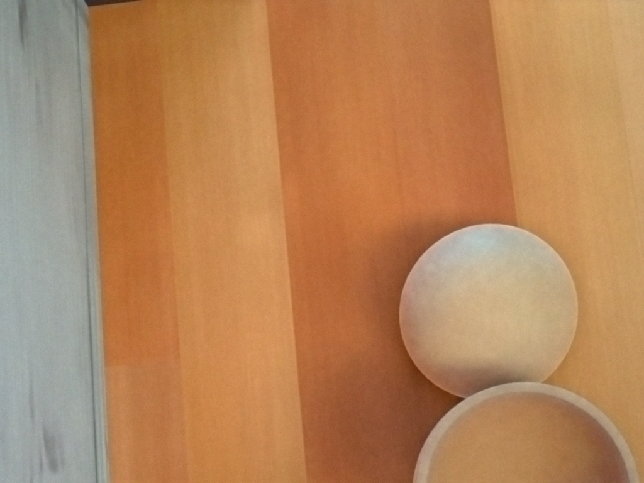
### Roughly how much farther back than the wooden ball at pixel (458, 315) is pixel (380, 116)? (in cm) Return JSON.
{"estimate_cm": 5.3}

### Judging from the image, how far is the wooden ball at pixel (458, 315) from pixel (387, 354)? (in cm) Return JSON.
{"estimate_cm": 4.3}

### What depth does the camera see pixel (570, 368) at? (in cm) Return JSON.
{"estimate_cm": 33.5}

### I want to know how far pixel (522, 457) is from the camera. (in cm) Return JSON.
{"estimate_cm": 29.4}

### what is distance of pixel (387, 354) to the camera
(in cm) Return JSON.
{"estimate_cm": 33.9}

### how far is pixel (491, 420) from pixel (522, 457) in real life
(in cm) Return JSON.
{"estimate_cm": 1.3}

